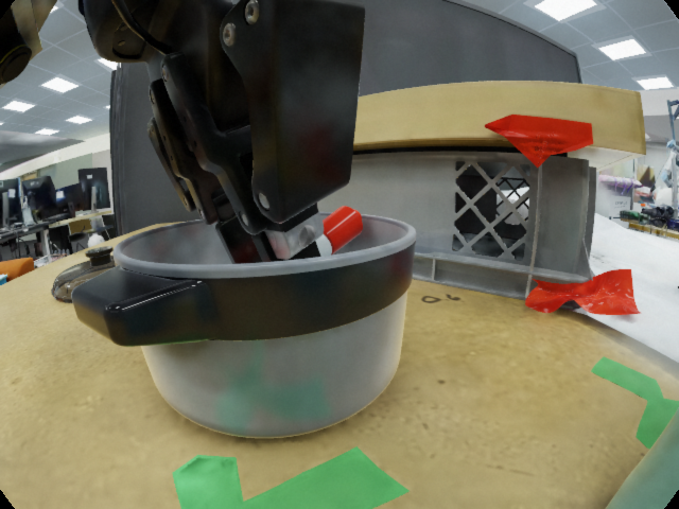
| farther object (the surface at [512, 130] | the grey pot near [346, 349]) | The surface at [512, 130]. |
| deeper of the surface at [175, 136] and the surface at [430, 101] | The surface at [430, 101]. |
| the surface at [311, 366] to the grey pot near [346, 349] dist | 1 centimeter. |
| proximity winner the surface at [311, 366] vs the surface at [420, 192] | The surface at [311, 366]. |
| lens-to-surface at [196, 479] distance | 6 centimeters. |
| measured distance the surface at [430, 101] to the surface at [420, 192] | 8 centimeters. |
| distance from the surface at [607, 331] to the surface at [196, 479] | 22 centimeters. |
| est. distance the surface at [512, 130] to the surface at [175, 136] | 19 centimeters. |
